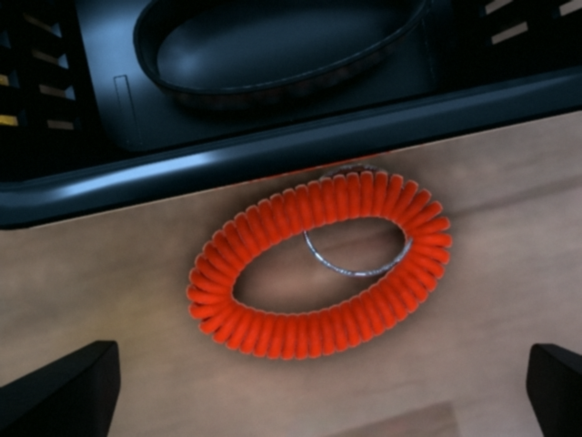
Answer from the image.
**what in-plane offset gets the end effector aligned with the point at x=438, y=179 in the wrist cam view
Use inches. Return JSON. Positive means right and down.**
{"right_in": 1.2, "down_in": -1.1}

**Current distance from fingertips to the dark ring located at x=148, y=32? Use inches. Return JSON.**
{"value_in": 3.0}

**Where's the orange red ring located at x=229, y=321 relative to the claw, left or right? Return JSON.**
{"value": "left"}

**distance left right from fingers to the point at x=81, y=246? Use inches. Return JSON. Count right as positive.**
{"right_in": -2.2}

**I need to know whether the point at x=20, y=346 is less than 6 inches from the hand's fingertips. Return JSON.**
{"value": true}

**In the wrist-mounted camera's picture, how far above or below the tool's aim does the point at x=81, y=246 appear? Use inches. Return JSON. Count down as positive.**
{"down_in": -0.5}

